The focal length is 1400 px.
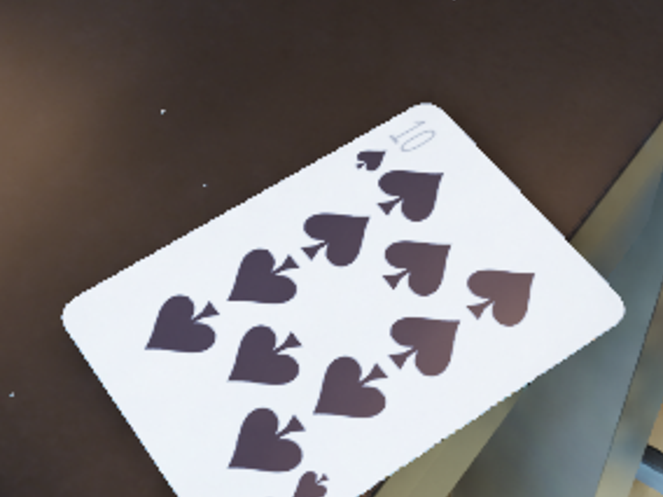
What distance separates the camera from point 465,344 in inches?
10.19

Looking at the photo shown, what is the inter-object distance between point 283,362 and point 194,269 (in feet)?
0.088

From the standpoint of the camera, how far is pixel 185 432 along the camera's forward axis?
9.86 inches

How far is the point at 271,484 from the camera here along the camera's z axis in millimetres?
245

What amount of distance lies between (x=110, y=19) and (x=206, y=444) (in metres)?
0.106

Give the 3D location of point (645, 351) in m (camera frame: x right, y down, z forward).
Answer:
(0.104, 0.034, 0.466)

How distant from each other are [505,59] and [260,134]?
0.182 feet

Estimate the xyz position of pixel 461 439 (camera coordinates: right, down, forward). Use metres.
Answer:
(0.031, 0.045, 0.336)

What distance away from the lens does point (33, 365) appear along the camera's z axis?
0.261 metres

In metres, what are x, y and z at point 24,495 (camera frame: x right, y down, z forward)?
(-0.053, 0.043, 0.247)

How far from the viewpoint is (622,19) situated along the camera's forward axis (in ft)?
0.996

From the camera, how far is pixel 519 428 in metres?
0.555

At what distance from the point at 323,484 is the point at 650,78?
114 mm

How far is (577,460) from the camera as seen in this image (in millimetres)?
544

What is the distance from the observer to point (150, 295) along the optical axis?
0.873 feet

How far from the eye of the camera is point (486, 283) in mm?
266

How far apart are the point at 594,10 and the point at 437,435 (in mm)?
109

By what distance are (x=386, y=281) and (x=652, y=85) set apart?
75 millimetres
